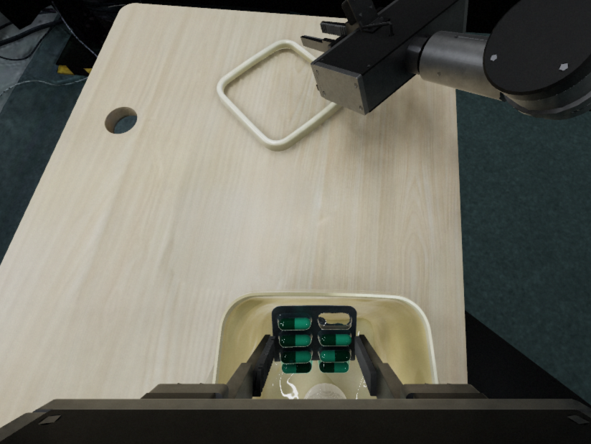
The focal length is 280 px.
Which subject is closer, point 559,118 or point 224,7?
point 559,118

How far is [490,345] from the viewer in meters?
0.568

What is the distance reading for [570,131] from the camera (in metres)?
1.042

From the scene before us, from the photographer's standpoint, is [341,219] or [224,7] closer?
[341,219]

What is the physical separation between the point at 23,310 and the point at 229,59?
1.499 feet

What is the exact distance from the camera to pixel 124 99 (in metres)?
0.466

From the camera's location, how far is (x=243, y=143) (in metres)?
0.424

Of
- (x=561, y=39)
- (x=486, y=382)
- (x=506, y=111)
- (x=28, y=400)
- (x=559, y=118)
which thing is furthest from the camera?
(x=506, y=111)

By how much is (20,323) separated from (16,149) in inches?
48.58

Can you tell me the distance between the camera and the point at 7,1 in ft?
3.714

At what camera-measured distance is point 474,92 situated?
0.235 metres

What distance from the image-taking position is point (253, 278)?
0.363 meters

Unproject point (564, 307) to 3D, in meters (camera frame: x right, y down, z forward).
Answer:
(0.890, 0.280, 0.862)

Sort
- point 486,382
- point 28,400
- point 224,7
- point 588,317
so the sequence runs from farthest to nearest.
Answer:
point 224,7
point 588,317
point 486,382
point 28,400

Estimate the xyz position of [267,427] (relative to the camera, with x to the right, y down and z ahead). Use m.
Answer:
(-0.007, 0.052, 0.073)

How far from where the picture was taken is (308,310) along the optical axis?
0.185 m

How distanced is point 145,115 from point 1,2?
1264mm

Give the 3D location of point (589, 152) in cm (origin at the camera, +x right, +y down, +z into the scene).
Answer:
(115.8, -27.2, 100.8)

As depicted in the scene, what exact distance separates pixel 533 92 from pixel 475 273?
95.1cm

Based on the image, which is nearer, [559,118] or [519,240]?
[559,118]

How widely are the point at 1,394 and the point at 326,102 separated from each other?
0.551m

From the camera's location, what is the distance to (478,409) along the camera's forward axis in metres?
0.076

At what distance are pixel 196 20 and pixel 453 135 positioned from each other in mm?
485
